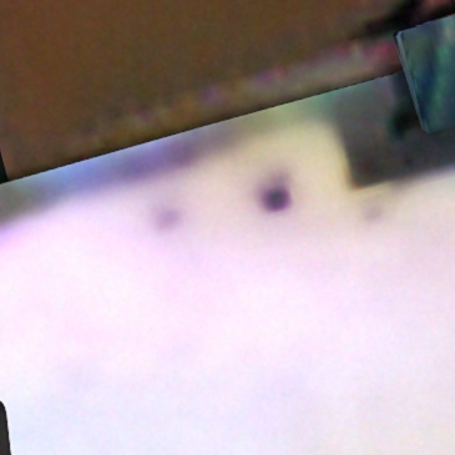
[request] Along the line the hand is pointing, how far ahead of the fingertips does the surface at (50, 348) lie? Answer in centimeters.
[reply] Roughly 6.9 centimeters.
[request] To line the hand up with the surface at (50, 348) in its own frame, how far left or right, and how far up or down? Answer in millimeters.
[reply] Left by 58 millimeters; down by 20 millimeters.
